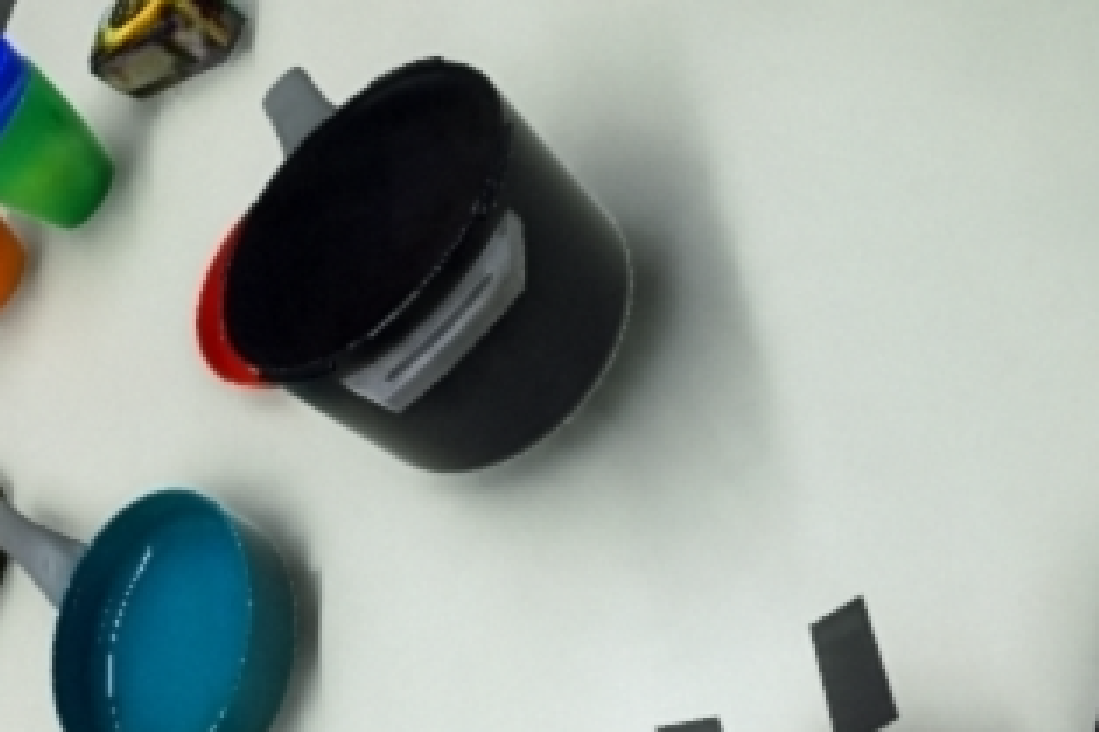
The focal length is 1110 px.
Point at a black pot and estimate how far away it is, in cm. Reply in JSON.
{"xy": [432, 201], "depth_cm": 39.1}
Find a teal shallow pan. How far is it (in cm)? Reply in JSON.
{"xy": [173, 586], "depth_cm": 38.5}
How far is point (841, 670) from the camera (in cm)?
27.5
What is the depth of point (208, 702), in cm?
35.0
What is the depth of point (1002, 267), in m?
0.316
